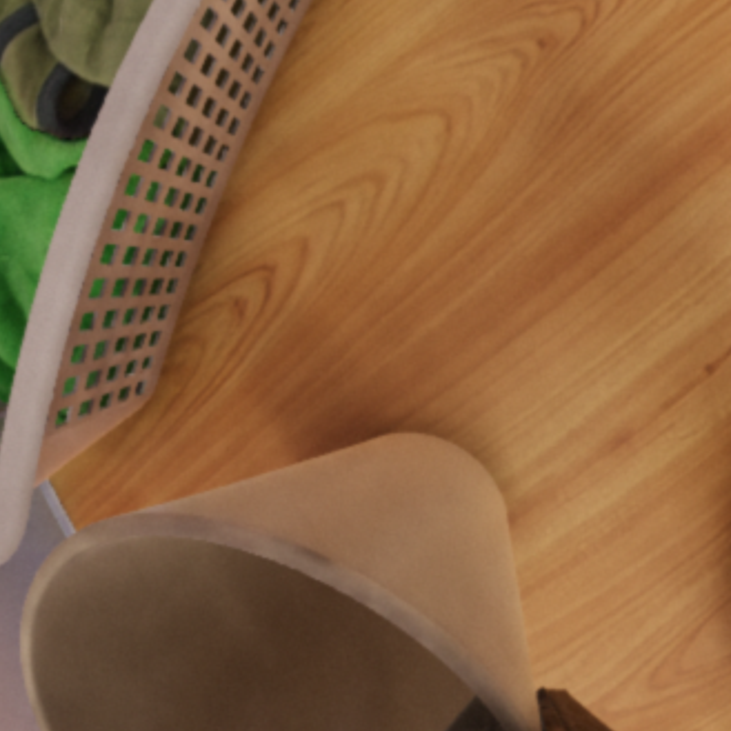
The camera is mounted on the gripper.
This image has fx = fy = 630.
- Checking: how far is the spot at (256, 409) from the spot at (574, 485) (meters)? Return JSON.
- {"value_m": 0.118}
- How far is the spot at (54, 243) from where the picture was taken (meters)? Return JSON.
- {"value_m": 0.140}
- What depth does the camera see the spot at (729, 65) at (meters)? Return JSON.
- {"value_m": 0.173}
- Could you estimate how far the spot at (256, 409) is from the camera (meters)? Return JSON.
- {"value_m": 0.238}
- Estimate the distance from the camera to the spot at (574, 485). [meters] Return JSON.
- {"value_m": 0.200}
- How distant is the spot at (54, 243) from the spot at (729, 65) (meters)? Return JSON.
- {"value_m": 0.218}
